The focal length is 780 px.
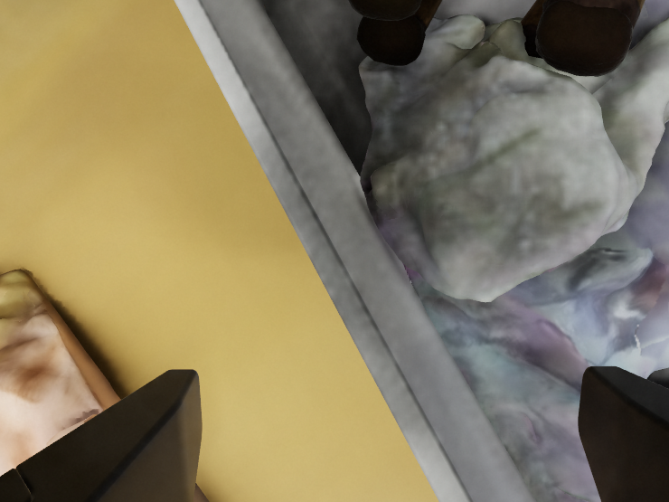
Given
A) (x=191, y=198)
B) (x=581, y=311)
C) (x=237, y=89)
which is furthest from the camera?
(x=191, y=198)

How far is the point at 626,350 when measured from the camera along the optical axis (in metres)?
0.264

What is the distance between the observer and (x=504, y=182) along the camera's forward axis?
229mm

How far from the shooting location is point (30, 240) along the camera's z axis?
356mm

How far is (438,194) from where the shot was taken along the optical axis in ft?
0.780

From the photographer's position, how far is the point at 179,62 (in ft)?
1.169

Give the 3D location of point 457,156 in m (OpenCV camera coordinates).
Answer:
(0.038, -0.029, 0.241)

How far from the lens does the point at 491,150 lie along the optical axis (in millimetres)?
229

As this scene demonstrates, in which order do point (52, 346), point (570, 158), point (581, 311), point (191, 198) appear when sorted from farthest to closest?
1. point (191, 198)
2. point (52, 346)
3. point (581, 311)
4. point (570, 158)

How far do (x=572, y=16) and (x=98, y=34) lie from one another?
232 mm

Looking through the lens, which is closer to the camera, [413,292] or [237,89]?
[237,89]

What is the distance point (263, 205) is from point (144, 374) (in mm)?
89

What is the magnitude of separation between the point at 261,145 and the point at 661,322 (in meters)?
0.164

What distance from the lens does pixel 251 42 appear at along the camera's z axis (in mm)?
226

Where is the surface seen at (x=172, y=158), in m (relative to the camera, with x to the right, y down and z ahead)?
(-0.073, -0.042, 0.348)

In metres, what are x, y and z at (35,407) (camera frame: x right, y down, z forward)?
(-0.115, 0.060, 0.295)

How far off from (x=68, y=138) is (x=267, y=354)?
142mm

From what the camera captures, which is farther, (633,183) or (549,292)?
(549,292)

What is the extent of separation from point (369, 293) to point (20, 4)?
300mm

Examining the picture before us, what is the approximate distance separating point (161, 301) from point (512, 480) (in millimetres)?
175

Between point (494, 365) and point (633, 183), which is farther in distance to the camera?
point (494, 365)

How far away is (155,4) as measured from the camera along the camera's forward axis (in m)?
0.365

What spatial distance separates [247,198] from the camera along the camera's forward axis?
337 millimetres
